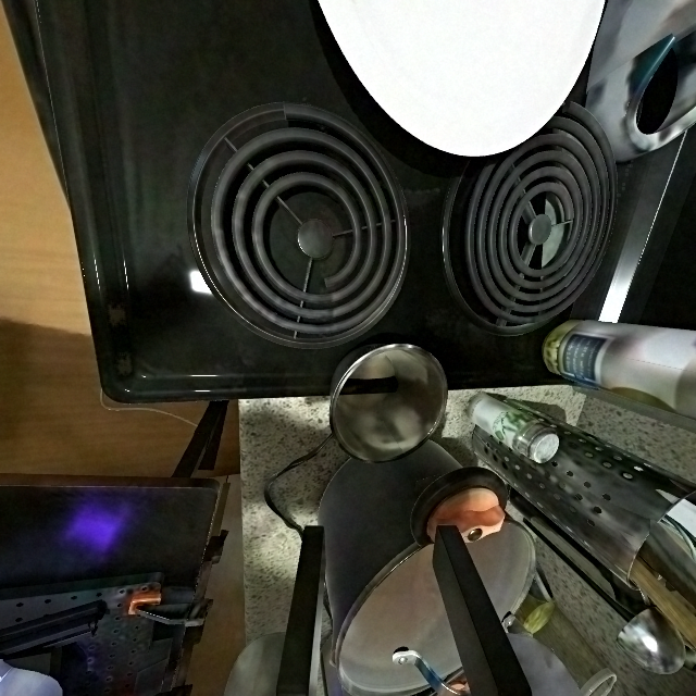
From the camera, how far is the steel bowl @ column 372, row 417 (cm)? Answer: about 23.7 cm
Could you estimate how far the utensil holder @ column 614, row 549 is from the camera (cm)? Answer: about 21.5 cm
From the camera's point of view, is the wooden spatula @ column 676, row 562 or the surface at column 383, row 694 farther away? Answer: the surface at column 383, row 694
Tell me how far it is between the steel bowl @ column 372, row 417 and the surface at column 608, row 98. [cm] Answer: about 37.5 cm
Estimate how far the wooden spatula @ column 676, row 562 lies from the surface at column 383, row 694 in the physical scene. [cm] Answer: about 29.2 cm
